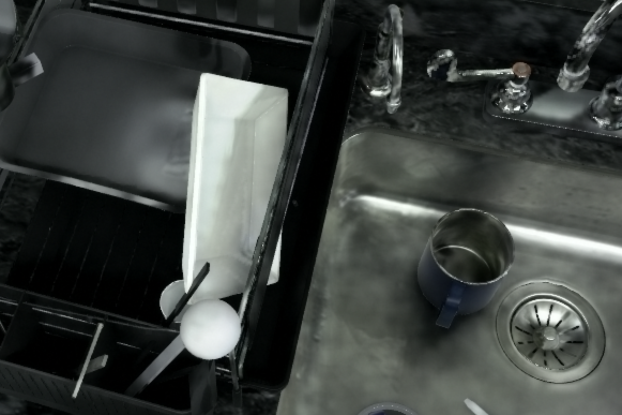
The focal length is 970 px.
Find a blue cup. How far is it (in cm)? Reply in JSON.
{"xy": [463, 283], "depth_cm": 100.5}
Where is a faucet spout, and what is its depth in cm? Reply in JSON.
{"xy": [589, 39], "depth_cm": 77.6}
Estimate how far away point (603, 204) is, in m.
1.06
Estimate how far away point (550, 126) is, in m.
1.02
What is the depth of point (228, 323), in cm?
74.4
